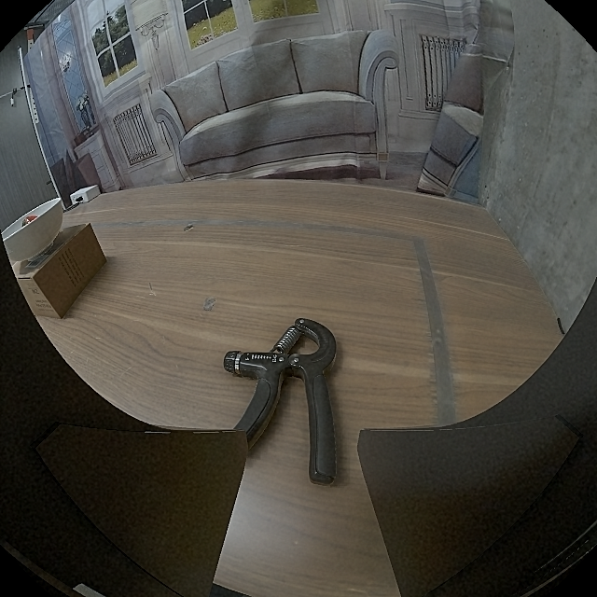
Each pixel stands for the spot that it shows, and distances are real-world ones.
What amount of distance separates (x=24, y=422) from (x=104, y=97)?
41.30 inches

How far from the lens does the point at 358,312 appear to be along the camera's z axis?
0.965ft

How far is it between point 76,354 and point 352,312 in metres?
0.35

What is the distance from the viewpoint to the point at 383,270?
0.35 meters

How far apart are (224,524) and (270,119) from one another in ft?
2.42

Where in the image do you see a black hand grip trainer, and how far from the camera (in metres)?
(274, 363), 0.225 metres

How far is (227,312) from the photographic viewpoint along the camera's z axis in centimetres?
30.2

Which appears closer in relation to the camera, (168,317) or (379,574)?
(379,574)

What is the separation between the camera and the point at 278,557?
122mm

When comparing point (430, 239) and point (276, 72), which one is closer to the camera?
point (430, 239)

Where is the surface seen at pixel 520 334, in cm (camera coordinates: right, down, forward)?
(27.9, 4.5, 25.2)

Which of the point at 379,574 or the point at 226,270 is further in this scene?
the point at 226,270

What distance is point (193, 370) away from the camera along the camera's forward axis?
243 mm

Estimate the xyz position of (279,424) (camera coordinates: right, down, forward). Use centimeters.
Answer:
(-1.6, 10.4, 20.3)

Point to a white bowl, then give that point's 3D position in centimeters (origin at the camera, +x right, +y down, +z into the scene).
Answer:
(19, 249), at (-40.4, -7.1, 22.8)

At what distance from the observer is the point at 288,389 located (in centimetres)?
22.8

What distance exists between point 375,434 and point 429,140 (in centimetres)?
64.3

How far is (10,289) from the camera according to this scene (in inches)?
0.53

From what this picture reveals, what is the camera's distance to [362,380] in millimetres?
231
